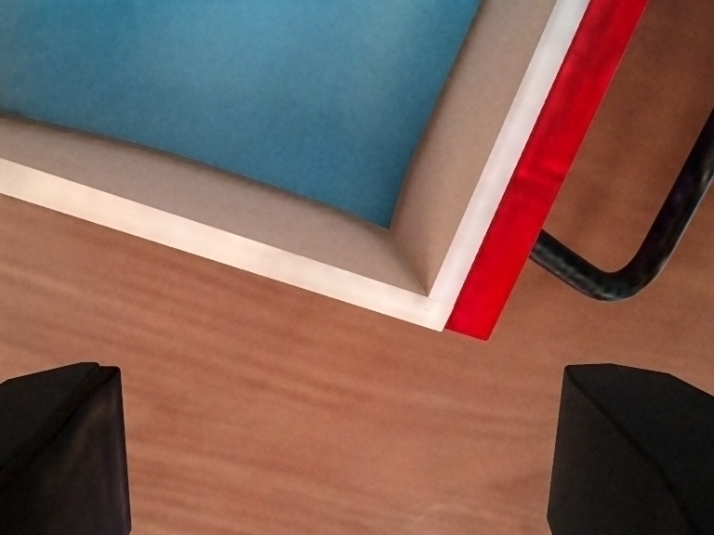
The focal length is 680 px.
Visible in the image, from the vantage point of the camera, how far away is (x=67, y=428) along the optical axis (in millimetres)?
64

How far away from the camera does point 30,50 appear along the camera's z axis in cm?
12.5

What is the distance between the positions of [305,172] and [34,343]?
106 millimetres

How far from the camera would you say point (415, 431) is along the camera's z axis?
9.07 inches

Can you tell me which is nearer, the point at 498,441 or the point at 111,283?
the point at 111,283

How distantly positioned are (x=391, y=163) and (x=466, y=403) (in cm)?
10.3

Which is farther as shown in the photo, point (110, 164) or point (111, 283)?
point (111, 283)

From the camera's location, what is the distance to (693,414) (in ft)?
0.207

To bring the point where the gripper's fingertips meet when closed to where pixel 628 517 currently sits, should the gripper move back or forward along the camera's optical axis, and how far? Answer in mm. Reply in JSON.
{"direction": "back", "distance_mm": 23}

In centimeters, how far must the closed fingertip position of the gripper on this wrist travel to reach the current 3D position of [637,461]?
3.6

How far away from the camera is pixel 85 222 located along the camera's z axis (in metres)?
0.194

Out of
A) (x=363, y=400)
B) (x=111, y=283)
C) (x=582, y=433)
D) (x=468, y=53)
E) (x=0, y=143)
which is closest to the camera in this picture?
(x=582, y=433)

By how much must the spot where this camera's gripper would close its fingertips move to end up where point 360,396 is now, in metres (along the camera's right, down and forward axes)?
(0.003, 0.022, 0.142)

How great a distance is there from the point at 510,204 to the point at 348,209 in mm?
50

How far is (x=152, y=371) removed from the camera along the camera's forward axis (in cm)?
21.2

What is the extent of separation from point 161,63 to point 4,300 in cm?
9.9

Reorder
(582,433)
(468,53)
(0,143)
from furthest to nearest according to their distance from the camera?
(468,53)
(0,143)
(582,433)

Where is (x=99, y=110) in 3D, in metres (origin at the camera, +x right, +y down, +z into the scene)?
(-0.052, -0.032, 0.137)

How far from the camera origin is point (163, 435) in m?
0.219

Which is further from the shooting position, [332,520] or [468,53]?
[332,520]

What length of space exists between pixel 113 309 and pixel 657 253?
15.4 cm

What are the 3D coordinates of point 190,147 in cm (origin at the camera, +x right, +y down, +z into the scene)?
(-3.7, -2.6, 14.9)

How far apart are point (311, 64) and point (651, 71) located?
0.108 metres

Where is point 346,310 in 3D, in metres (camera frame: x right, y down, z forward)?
(-0.003, 0.014, 0.213)

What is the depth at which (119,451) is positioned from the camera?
0.078 metres

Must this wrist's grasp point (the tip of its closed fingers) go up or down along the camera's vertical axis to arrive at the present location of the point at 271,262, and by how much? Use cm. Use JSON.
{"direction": "up", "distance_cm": 2.2}

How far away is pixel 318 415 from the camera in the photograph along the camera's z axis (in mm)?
224
